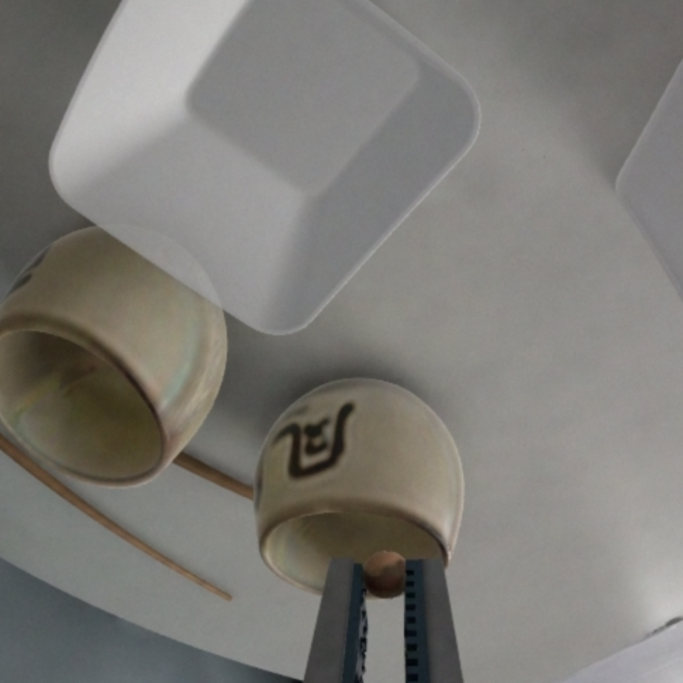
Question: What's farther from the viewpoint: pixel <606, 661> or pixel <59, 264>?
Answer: I think pixel <606, 661>.

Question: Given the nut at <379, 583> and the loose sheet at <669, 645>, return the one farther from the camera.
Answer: The loose sheet sits farther back.

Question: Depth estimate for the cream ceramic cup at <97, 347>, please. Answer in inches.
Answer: Somewhere near 4.8 inches.

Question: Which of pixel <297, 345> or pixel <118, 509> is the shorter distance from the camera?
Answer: Pixel <297, 345> is nearer.

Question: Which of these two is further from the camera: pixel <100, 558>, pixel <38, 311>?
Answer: Looks like pixel <100, 558>.

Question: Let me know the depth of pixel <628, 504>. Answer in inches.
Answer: Estimated at 9.3 inches.

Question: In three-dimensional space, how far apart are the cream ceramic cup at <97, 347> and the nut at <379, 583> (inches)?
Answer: Around 3.4 inches.

